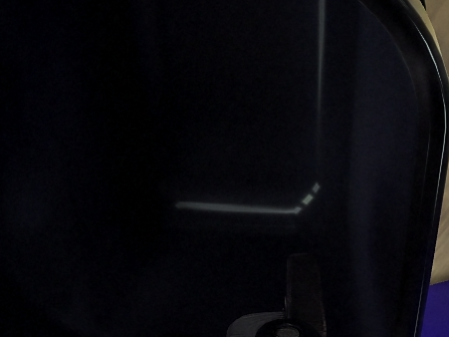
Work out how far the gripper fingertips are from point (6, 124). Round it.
5 inches in a straight line.
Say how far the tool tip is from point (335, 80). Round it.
My estimate: 5 inches.
